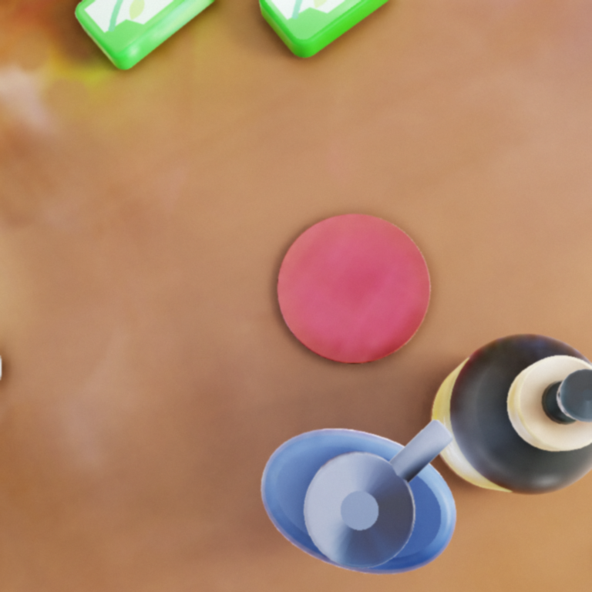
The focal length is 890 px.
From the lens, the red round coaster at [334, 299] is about 53.4 cm away.
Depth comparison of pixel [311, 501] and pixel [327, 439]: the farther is pixel [327, 439].
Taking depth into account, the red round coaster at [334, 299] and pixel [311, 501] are 26.3 cm apart.
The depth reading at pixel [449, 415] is 41.8 cm.
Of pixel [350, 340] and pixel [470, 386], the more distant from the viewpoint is pixel [350, 340].
